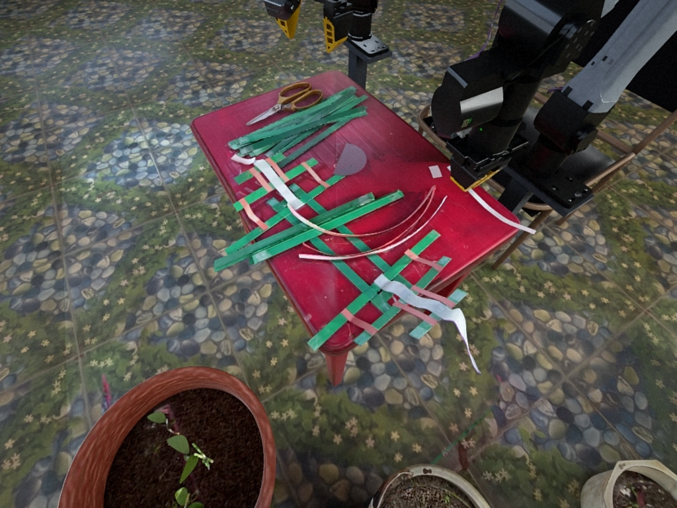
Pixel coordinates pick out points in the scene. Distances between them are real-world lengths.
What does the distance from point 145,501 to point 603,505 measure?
930 millimetres

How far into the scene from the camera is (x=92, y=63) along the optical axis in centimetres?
174.1

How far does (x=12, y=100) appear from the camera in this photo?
1554 millimetres

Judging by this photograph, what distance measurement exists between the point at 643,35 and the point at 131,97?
77.49 inches

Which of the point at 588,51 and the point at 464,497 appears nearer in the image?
the point at 464,497

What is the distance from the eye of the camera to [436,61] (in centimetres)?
178.6

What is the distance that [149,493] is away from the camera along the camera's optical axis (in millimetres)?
578

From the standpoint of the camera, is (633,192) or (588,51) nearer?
(588,51)

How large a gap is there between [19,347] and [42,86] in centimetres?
151.5

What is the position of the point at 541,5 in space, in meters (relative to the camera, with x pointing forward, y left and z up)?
(0.292, -0.197, 0.240)

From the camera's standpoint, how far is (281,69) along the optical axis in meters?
1.728

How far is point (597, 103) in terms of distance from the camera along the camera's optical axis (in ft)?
1.432

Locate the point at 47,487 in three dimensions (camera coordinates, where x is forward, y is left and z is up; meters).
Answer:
(0.739, 0.715, -0.573)

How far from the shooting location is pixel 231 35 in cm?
192.9

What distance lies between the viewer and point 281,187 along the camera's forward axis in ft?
1.848

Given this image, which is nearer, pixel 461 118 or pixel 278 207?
pixel 461 118

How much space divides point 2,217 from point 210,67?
1230 mm
